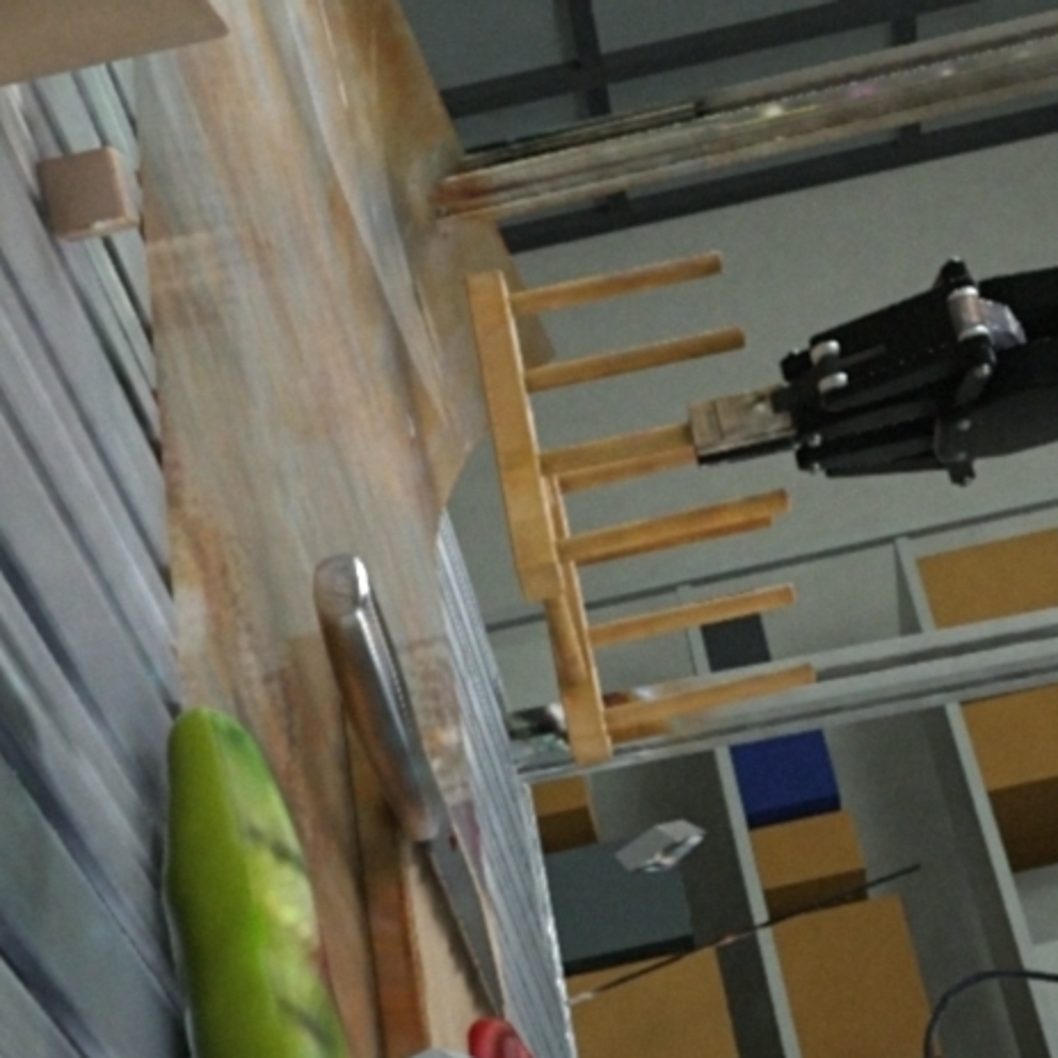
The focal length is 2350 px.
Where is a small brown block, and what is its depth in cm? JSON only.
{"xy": [101, 197], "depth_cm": 51.5}
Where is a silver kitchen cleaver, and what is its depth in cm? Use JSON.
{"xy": [355, 638], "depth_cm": 68.6}
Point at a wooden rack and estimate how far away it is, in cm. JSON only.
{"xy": [538, 483], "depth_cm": 88.9}
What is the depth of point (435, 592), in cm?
127.1
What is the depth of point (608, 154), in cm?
121.6
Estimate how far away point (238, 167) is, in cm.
85.0
